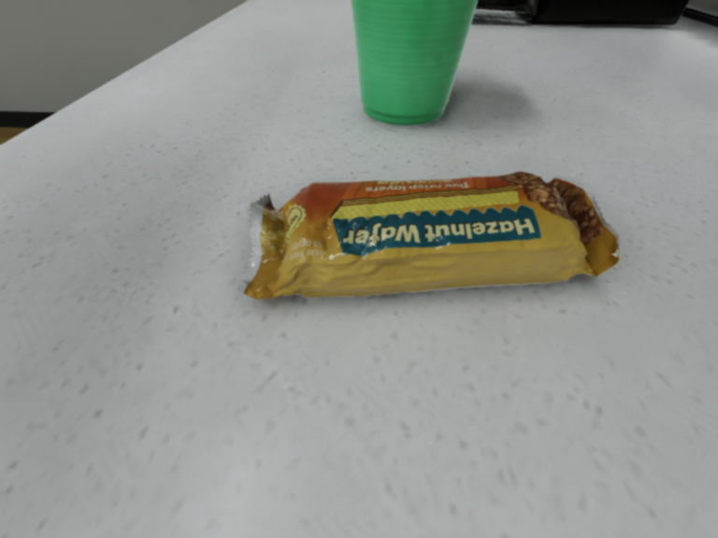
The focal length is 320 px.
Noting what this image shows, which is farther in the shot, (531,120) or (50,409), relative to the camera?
(531,120)

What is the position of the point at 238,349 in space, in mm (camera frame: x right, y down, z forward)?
(-38, 25, 101)

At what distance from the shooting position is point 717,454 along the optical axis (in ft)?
0.264

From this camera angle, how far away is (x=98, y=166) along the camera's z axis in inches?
6.91

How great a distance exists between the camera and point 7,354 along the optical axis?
3.95 inches

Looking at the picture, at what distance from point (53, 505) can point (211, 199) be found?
119 millimetres

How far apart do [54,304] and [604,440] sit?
17.5cm

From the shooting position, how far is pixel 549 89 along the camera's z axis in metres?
0.247

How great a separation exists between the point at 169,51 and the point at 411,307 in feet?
1.232

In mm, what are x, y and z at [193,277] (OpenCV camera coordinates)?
(-62, 3, 121)

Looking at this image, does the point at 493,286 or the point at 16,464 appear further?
the point at 493,286

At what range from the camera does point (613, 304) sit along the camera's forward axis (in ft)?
0.365

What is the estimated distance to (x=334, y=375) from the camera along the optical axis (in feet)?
0.312

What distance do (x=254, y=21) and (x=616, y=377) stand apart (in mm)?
518

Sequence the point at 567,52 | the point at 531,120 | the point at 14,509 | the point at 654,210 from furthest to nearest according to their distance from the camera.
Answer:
the point at 567,52 → the point at 531,120 → the point at 654,210 → the point at 14,509

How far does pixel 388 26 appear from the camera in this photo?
164 mm

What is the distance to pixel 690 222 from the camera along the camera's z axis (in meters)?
0.140
